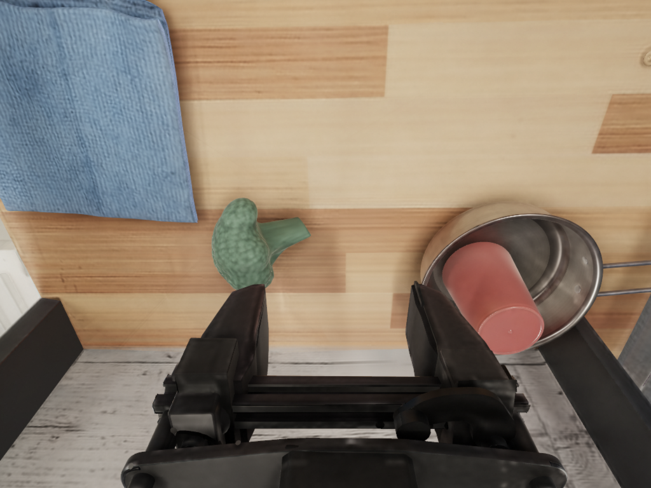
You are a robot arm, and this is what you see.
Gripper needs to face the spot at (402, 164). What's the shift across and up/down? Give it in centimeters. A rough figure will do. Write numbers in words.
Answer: Four centimetres right, three centimetres up.
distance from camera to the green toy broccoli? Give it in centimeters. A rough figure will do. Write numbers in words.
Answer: Nineteen centimetres.
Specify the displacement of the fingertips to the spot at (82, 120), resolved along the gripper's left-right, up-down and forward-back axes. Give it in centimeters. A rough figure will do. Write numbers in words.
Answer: Twelve centimetres left, six centimetres up, eight centimetres forward.
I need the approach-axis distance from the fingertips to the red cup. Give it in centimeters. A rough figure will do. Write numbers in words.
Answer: Five centimetres.
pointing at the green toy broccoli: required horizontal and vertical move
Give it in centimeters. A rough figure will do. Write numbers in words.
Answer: Four centimetres left, zero centimetres up.
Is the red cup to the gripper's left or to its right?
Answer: Right.
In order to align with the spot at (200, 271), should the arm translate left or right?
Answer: Left.
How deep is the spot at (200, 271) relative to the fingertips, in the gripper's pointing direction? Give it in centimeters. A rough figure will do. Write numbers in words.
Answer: Nine centimetres.
